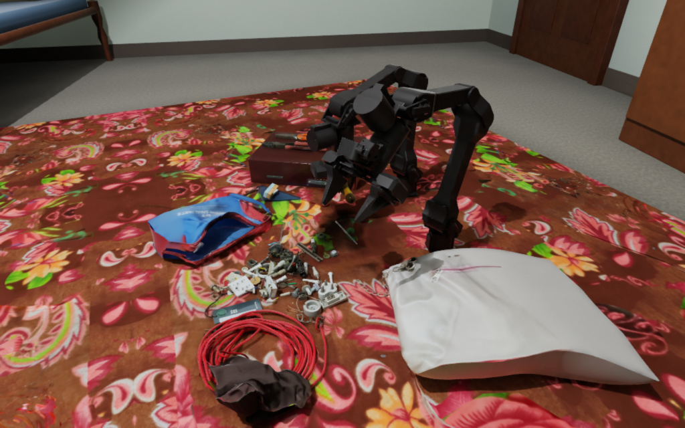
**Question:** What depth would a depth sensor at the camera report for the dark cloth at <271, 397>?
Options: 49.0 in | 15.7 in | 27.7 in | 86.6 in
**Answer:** 27.7 in

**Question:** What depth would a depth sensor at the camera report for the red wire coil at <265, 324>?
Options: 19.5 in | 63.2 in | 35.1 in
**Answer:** 35.1 in

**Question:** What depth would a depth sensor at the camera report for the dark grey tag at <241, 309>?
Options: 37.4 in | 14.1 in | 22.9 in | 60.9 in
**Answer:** 37.4 in

